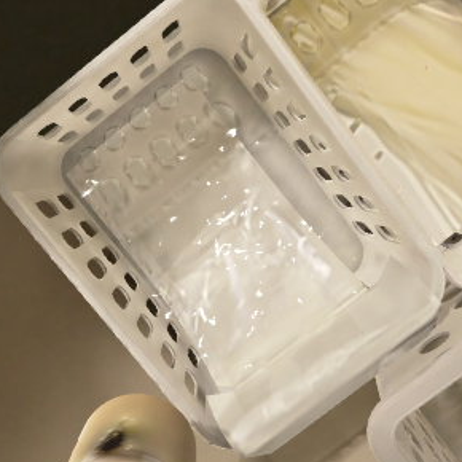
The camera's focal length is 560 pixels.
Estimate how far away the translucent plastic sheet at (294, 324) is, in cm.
25.1
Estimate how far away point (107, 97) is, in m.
0.256
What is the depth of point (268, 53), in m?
0.219
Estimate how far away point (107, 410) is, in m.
0.179
